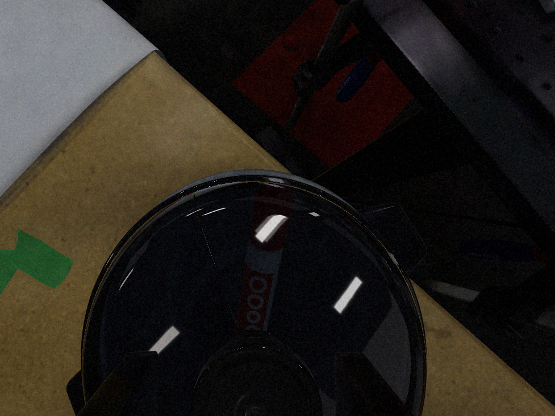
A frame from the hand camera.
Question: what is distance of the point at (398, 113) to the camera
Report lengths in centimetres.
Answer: Approximately 100 cm

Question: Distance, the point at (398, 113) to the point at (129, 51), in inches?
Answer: Approximately 42 in

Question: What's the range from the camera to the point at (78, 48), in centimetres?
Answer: Approximately 14 cm

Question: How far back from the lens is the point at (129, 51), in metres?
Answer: Approximately 0.15 m

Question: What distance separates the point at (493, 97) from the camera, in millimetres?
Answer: Approximately 178 mm

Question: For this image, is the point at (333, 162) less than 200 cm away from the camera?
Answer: Yes

